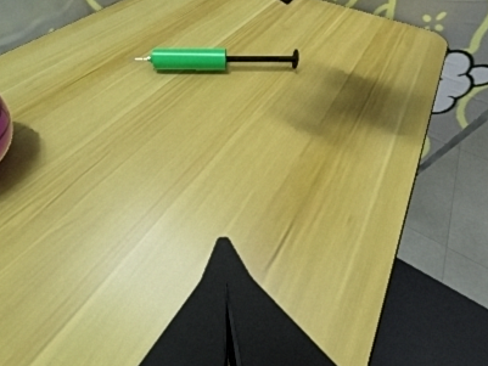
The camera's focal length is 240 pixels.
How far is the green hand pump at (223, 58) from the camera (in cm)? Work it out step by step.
Real size ≈ 26.1 cm
Endpoints: (128, 58), (299, 58)
Size in the image = 299 - 128 = 171 px
Distance = focal length * real size / size in the image = 240 * 26.1 / 171 = 36.6 cm
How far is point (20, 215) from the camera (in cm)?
23.6
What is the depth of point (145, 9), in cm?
49.4
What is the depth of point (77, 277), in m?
0.206
